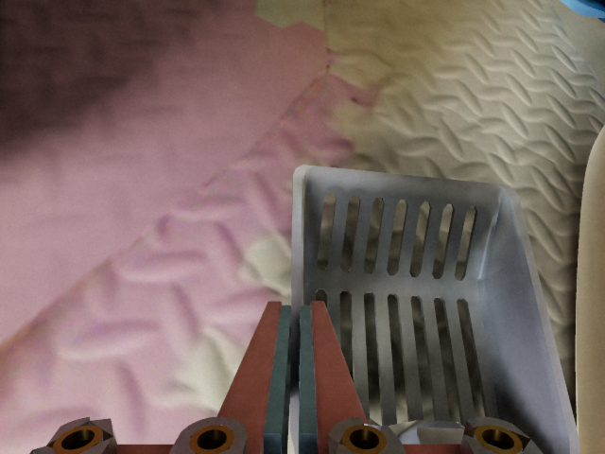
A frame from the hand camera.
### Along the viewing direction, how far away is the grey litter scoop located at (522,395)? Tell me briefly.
5.1 inches, roughly.

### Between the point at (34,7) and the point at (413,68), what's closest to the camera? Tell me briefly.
It looks like the point at (34,7) is nearer.

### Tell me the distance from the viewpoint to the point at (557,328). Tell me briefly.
Close to 7.1 inches.

